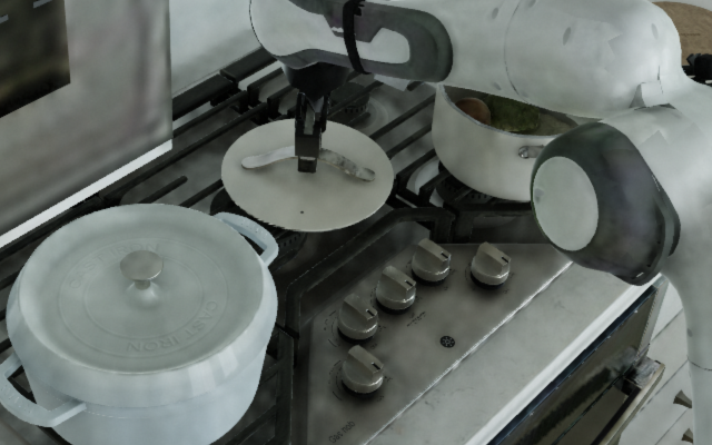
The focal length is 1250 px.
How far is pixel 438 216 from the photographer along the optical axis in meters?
1.433

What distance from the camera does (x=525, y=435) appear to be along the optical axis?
1.421 meters

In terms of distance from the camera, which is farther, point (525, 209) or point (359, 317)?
point (525, 209)

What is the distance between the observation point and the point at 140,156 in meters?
0.729

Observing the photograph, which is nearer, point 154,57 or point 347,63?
point 154,57

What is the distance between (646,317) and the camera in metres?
1.586

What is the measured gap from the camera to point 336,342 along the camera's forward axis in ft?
4.319

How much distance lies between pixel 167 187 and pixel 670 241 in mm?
721

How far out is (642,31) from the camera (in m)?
0.913

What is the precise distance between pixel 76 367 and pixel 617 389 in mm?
832

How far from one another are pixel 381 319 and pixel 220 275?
0.246m

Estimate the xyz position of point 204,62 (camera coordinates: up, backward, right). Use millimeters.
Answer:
(214, -1666, -203)

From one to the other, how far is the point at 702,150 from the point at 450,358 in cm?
49.3

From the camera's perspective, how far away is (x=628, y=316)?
151.8cm

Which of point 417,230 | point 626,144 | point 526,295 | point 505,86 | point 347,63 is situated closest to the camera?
point 626,144

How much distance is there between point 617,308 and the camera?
143.1 centimetres

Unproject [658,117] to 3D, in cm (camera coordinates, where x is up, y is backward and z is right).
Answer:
(7.6, -90.4, 21.8)

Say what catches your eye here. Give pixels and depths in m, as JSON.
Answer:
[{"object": "stove knob", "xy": [363, 368], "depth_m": 1.252}, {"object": "light blue large pot", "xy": [65, 416], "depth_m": 1.053}]
